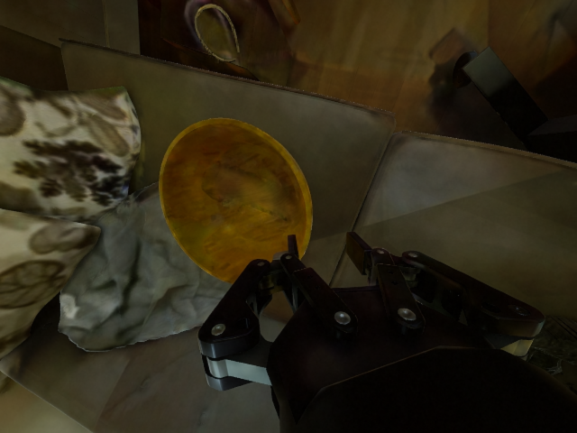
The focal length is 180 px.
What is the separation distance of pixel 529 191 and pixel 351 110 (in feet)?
1.013

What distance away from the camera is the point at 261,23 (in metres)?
0.464

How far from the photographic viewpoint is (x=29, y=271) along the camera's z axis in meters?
0.398

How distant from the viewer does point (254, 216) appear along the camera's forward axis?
0.426 meters

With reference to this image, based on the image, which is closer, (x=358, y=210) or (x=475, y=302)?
(x=475, y=302)

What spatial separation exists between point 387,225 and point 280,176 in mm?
235

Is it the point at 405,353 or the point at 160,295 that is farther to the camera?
the point at 160,295

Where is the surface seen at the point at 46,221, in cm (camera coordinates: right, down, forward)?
(-54.3, 1.1, 40.6)

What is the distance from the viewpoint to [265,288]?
11.7 centimetres

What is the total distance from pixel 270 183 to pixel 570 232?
19.62 inches

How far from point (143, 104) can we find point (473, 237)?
733 mm

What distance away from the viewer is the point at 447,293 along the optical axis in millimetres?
102

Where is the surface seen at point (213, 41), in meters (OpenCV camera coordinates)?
(-0.199, -0.462, 0.480)

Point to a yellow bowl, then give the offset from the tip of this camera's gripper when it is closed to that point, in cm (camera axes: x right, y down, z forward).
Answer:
(236, 164), offset (-13.8, -13.2, 20.7)

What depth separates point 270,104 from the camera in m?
0.356

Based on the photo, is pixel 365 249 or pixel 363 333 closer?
pixel 363 333

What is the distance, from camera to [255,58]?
0.495 m

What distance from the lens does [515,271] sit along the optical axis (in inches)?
12.55
